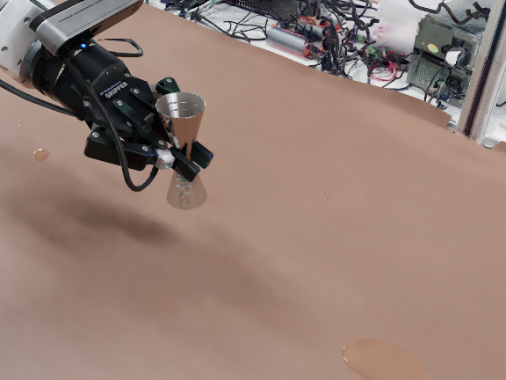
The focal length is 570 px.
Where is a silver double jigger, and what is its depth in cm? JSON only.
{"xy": [170, 106], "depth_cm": 56.4}
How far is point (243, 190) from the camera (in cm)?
74.7
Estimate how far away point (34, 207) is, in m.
0.698
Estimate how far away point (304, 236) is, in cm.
69.1
